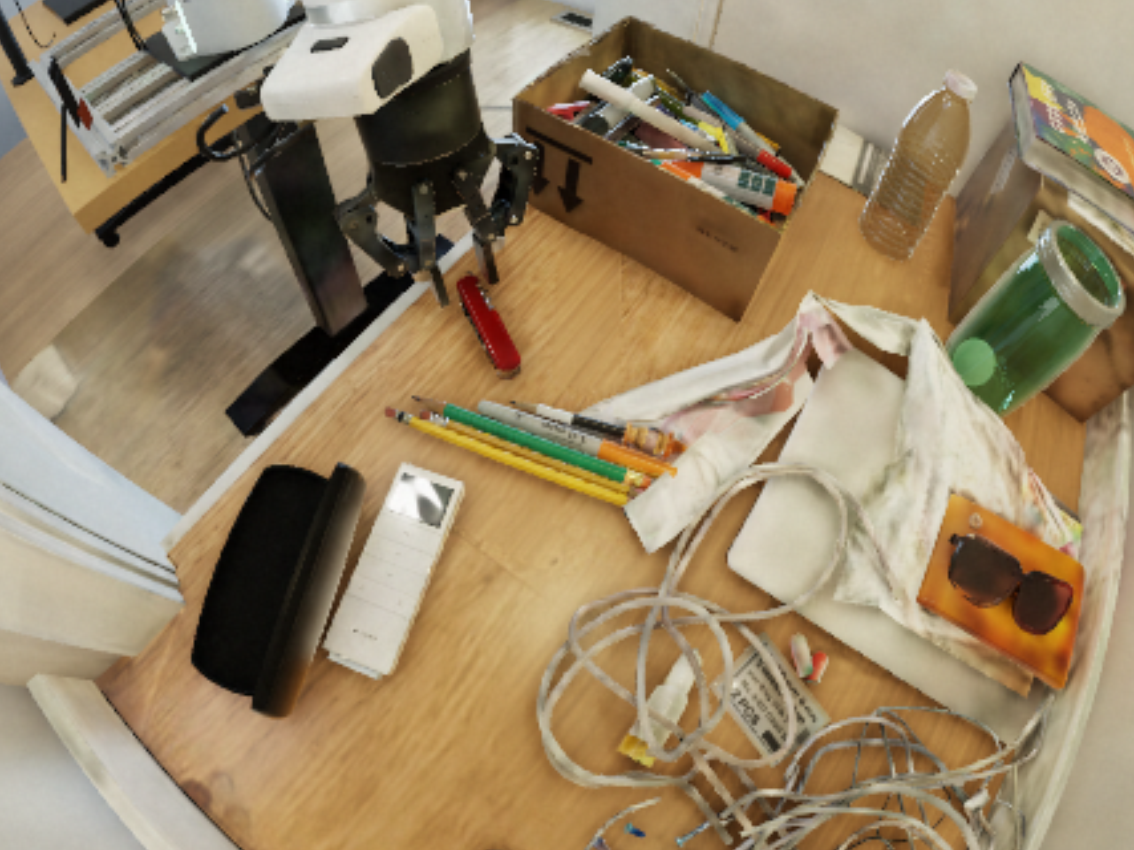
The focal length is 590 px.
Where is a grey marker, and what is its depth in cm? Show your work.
Position in the image: (495, 410)
Endpoints: (478, 405), (599, 448)
Size in pixels = √((599 - 478)² + (448 - 405)²) = 128 px
Actual size ≈ 8.6 cm
Depth = focal length · actual size / size in pixels = 590 · 8.6 / 128 = 39.6 cm
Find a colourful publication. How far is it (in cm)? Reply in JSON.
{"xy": [1068, 158], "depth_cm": 27.3}
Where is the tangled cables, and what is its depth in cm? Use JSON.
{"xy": [917, 784], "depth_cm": 21.3}
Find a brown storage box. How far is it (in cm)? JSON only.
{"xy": [721, 269], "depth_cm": 41.0}
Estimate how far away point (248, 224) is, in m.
1.534
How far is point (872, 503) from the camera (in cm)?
33.6
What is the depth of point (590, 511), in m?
0.365
